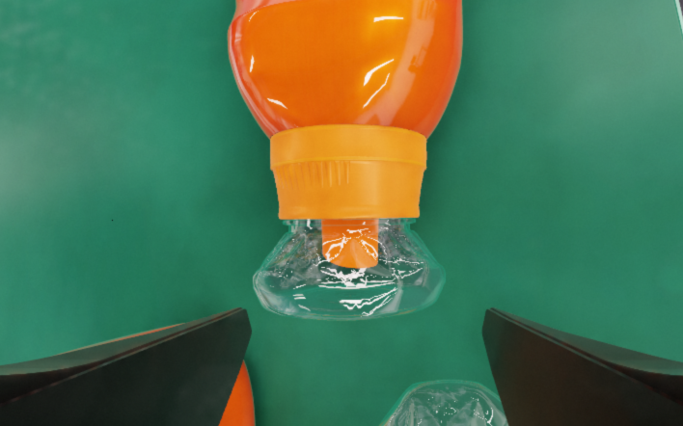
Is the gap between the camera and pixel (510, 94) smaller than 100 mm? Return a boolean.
false
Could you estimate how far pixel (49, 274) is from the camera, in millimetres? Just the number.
251
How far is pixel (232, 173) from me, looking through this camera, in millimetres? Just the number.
204
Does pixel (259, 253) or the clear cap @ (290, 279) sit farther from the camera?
pixel (259, 253)
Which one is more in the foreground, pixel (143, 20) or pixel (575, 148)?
pixel (575, 148)
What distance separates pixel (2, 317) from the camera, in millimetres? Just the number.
265
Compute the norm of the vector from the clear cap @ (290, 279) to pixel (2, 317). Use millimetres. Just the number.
242
